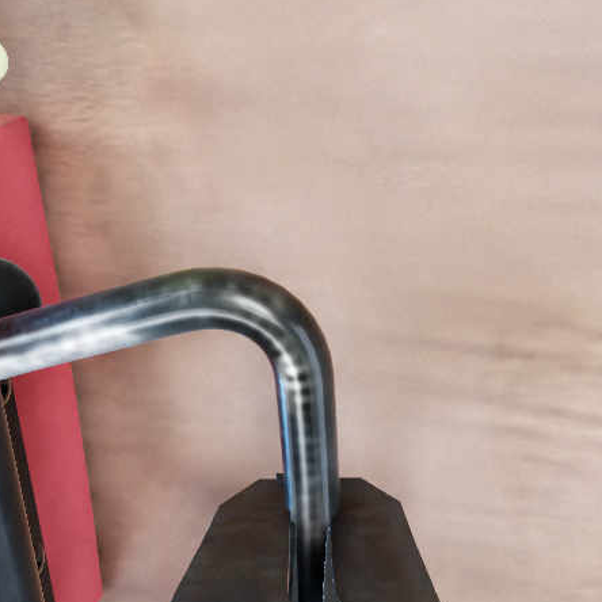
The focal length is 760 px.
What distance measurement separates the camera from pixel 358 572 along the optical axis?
0.336 ft

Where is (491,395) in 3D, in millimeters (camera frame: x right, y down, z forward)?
(36, 18, 142)

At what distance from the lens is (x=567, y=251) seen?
127mm

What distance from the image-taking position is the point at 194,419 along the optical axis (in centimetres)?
16.0

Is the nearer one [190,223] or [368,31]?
[368,31]

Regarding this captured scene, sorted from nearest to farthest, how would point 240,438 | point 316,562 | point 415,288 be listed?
point 316,562 < point 415,288 < point 240,438

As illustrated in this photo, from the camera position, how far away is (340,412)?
0.151 metres

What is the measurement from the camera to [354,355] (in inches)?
5.70

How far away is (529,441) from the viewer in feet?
0.472

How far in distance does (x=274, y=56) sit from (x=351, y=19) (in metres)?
0.014

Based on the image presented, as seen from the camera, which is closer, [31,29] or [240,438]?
[31,29]

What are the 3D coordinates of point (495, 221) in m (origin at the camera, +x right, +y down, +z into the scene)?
(0.033, -0.013, 0.128)

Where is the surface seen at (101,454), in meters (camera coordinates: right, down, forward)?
(-0.044, 0.034, 0.170)

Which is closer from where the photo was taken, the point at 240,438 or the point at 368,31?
the point at 368,31

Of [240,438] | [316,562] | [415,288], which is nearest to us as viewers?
[316,562]

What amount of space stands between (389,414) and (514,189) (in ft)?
0.165

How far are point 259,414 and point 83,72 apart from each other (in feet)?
0.235

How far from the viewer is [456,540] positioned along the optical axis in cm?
15.8

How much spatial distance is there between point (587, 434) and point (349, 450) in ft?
0.153

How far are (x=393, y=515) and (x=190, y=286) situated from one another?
4.7 centimetres

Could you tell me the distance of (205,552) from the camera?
0.106 metres

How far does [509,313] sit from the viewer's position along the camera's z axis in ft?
0.440

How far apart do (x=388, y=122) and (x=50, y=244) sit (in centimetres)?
6.9
